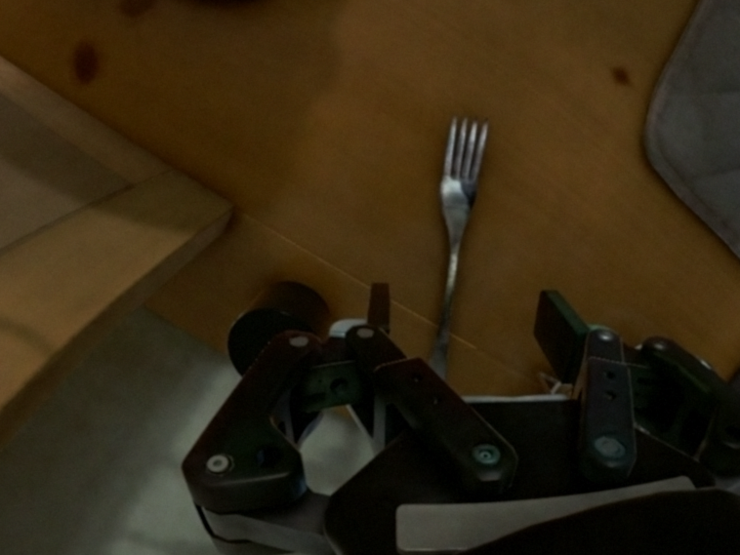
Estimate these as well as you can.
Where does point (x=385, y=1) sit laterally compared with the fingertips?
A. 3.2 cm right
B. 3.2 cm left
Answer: B.
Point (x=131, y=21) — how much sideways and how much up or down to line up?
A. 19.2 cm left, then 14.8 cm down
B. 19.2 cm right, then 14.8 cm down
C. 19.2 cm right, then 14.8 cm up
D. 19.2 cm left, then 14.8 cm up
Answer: D.
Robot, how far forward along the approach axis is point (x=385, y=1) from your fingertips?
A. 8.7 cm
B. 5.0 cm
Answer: A.
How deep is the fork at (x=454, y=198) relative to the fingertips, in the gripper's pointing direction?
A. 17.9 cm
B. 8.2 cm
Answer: B.
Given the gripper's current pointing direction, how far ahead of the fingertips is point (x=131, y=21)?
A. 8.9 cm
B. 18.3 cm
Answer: A.
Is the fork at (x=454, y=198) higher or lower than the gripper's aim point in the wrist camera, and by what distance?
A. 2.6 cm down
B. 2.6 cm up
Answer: B.
